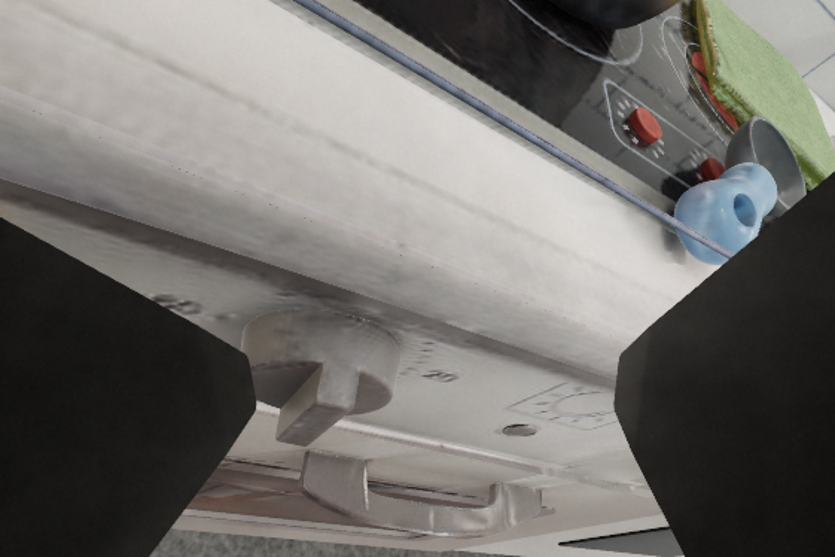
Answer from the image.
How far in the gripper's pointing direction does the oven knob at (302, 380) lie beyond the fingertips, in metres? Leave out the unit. 0.029
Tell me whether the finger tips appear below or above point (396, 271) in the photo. below
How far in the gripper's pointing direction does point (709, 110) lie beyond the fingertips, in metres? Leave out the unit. 0.148
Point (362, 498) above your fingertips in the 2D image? no
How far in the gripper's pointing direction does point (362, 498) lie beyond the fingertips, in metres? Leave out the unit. 0.090
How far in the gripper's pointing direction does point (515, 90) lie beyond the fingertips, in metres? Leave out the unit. 0.060
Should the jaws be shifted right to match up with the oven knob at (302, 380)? no
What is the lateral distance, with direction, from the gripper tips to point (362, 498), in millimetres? 40 to the left
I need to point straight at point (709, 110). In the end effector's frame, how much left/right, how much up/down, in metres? 0.104 to the right, 0.040 up
